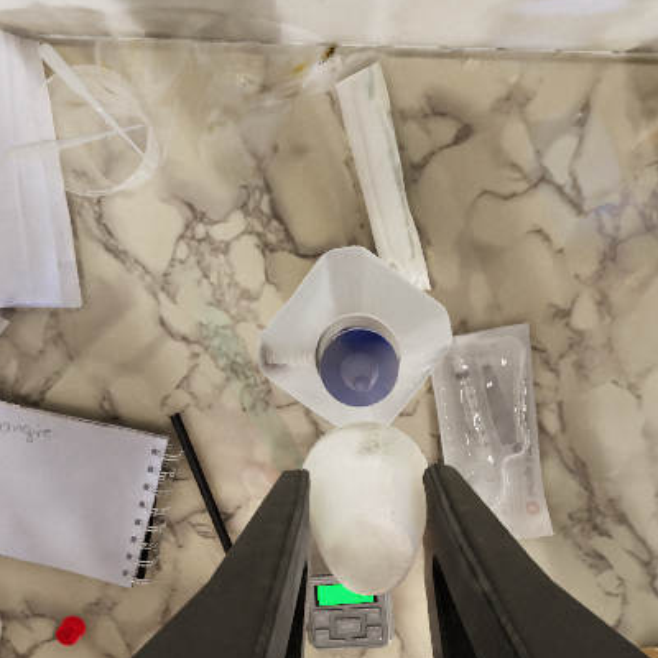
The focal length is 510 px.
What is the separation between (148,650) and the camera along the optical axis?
0.048 m

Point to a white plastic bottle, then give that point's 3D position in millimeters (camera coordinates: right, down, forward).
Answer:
(354,298), at (9, -10, 171)

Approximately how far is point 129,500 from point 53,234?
0.184 metres

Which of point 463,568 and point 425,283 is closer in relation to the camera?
point 463,568

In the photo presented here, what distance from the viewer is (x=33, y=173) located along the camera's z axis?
339 mm

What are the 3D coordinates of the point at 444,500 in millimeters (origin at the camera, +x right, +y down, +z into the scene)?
(18, 26, 77)

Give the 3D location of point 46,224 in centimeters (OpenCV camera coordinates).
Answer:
(-18.4, -6.8, 34.4)

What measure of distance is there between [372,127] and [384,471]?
285 millimetres

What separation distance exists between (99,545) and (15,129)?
0.914 feet

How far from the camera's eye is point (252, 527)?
7.1cm

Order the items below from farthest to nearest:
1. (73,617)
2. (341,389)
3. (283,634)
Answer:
(73,617), (341,389), (283,634)

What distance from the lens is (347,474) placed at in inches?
3.38

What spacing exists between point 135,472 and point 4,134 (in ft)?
0.764

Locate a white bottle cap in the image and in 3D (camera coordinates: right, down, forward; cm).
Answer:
(356, 502), at (0.4, 2.7, 7.9)

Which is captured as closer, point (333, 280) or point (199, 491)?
point (333, 280)

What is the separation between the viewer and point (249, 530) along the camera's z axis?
0.071m

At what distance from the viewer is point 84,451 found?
34.6 centimetres

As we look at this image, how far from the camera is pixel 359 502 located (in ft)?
0.259

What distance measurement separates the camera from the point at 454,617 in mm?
79

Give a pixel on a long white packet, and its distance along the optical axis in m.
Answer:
(379, 152), 0.328 m
